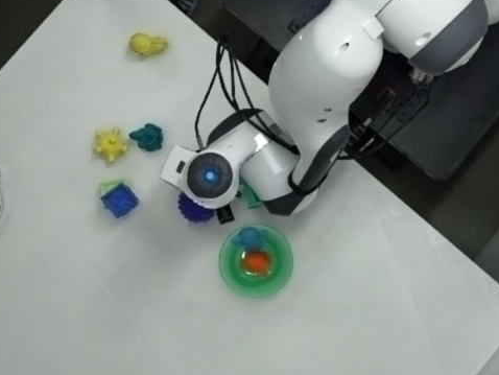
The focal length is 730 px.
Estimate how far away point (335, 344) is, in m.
1.583
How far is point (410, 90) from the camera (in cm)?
148.7
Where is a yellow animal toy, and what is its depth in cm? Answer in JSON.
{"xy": [141, 45], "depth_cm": 149.3}
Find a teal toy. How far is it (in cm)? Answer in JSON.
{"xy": [150, 131], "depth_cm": 150.8}
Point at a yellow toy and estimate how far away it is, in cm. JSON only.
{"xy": [105, 142], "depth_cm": 150.5}
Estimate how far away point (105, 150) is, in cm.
150.8
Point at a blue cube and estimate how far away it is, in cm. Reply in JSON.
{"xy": [121, 205], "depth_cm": 145.1}
